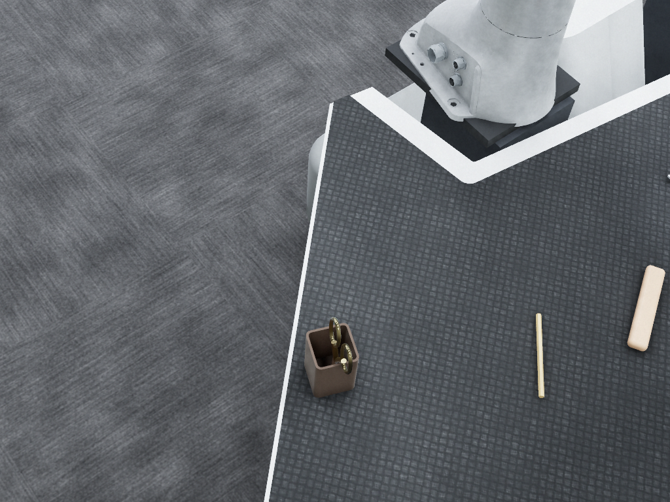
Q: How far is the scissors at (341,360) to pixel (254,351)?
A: 95.0cm
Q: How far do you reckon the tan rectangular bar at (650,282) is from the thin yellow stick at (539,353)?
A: 16.9cm
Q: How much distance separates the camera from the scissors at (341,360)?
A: 94.6cm
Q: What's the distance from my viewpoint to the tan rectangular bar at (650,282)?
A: 110.0cm
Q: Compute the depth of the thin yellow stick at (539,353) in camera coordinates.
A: 104.6cm
